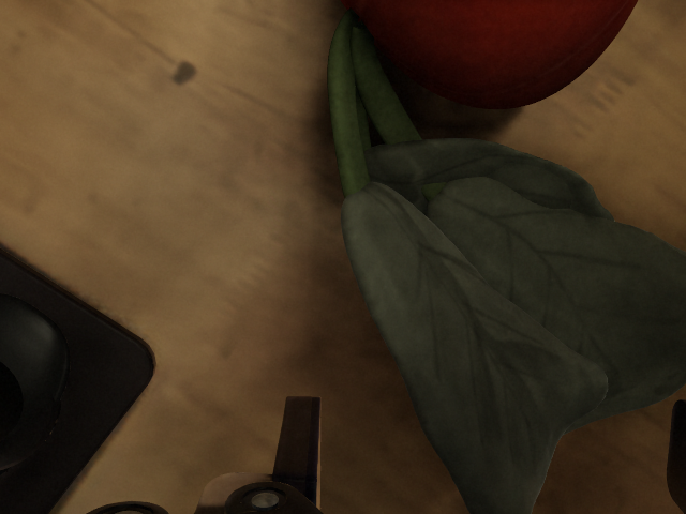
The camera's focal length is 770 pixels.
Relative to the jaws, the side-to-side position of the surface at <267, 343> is 5.3 cm left.
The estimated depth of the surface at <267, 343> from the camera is 22.1 cm.
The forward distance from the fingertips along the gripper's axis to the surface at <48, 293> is 4.8 cm.
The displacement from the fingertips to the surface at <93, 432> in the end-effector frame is 10.2 cm left, 2.5 cm down and 4.6 cm forward.
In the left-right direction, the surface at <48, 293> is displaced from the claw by 11.2 cm left.
